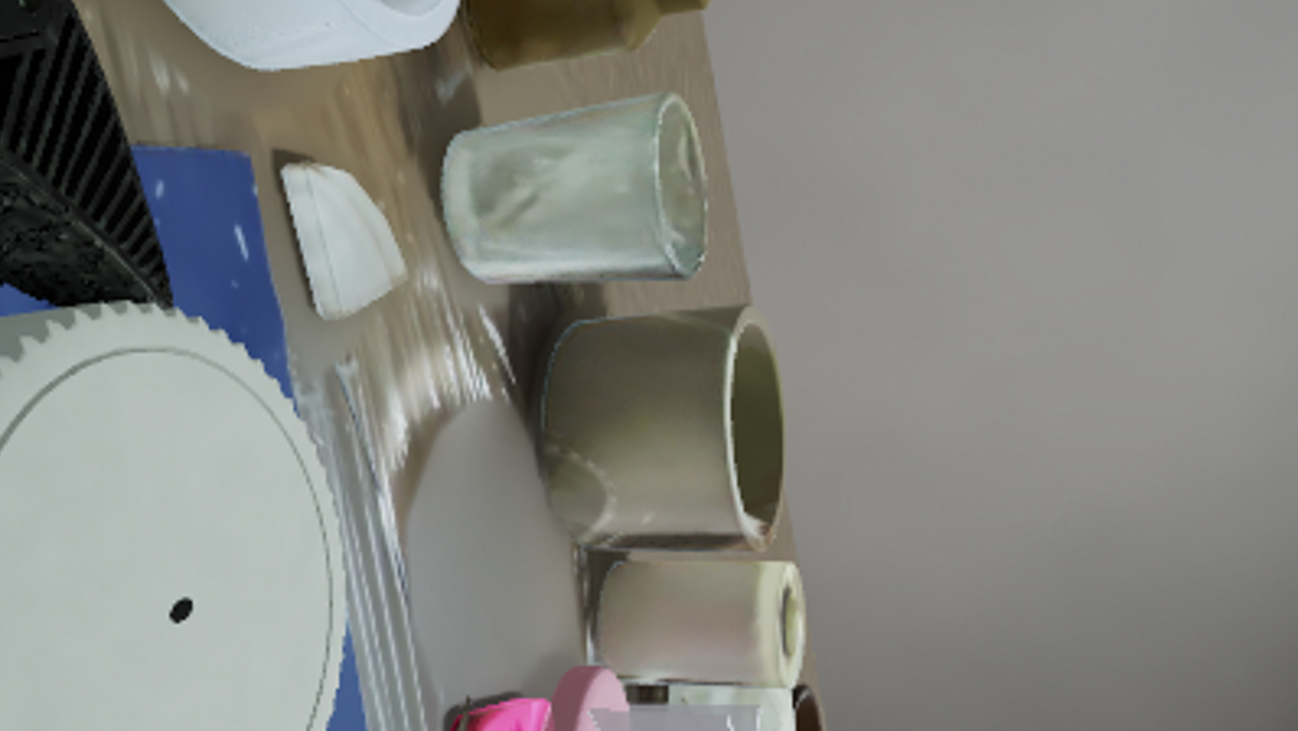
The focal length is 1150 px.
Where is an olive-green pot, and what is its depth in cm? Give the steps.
Location: (706, 425)
Opposite edges: (663, 313), (663, 551)
Span in the image = 551 - 313 = 238 px
Real span ≈ 9.0 cm
Distance from the camera = focal length * real span / span in the image = 1150 * 9.0 / 238 = 43.5 cm
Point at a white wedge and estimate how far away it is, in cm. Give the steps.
Location: (347, 256)
Opposite edges: (329, 166), (365, 303)
Span in the image = sqrt((365 - 329)^2 + (303 - 166)^2) = 142 px
Real span ≈ 3.5 cm
Distance from the camera = focal length * real span / span in the image = 1150 * 3.5 / 142 = 28.3 cm
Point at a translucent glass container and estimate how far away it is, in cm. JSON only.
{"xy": [621, 174], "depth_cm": 33.3}
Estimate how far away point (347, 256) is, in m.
0.293
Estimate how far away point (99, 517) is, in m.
0.151
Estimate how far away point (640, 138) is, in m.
0.331
